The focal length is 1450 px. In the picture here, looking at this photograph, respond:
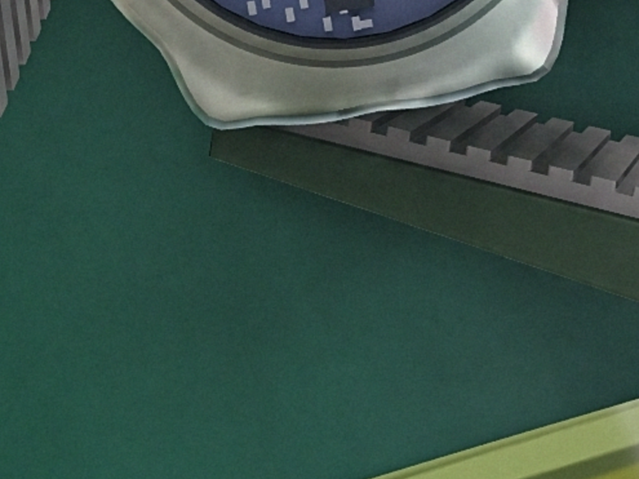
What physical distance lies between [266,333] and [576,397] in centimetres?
4.1

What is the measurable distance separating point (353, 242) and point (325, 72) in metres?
0.07

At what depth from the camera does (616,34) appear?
174mm

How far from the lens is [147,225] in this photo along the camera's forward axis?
182mm

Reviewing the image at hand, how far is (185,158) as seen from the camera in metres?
0.18

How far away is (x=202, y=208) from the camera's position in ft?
0.59

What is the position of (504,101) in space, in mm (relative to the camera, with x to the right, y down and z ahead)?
(23, -17, 177)

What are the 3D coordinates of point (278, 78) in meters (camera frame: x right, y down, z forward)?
(-0.003, -0.013, 0.116)

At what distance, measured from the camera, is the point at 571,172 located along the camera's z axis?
140 millimetres

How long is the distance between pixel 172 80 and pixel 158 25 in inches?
2.41

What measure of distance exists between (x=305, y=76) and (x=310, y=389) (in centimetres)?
8.0

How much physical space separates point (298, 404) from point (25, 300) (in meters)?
0.04

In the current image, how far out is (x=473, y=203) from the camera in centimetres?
14.4

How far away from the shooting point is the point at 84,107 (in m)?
0.18

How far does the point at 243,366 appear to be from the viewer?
188mm

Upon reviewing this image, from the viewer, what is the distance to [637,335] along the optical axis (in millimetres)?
186

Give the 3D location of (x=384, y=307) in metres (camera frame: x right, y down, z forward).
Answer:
(0.008, 0.009, 0.185)

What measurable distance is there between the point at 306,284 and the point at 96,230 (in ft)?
0.09
